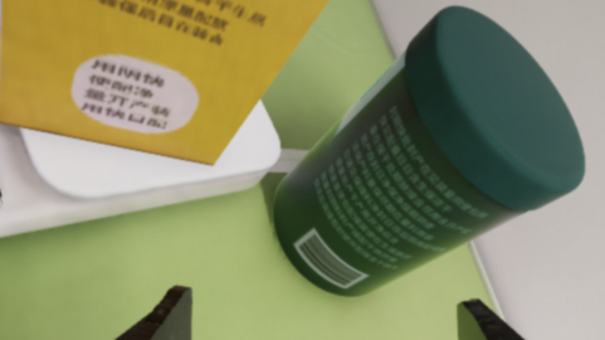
(1) Quick check: the green tin at (344, 213) or the green canister, which is closer to the claw?
A: the green tin B: the green canister
Solution: B: the green canister
(2) Which direction and how far sideways to align the fingertips with the surface at (9, 103)?
A: right 13 cm B: left 13 cm
Solution: B: left 13 cm
(3) Are the gripper and the surface at (82, 147) aligned to within 5 cm?
A: No B: Yes
Solution: A: No
(4) How deep is the surface at (9, 103) relative to the fingertips, in the gripper's pointing direction?
A: 7 cm B: 12 cm
Solution: B: 12 cm
(5) how far do the fingers have to go forward to get to the surface at (82, 147)
A: 13 cm B: 8 cm C: 23 cm D: 41 cm
Solution: A: 13 cm
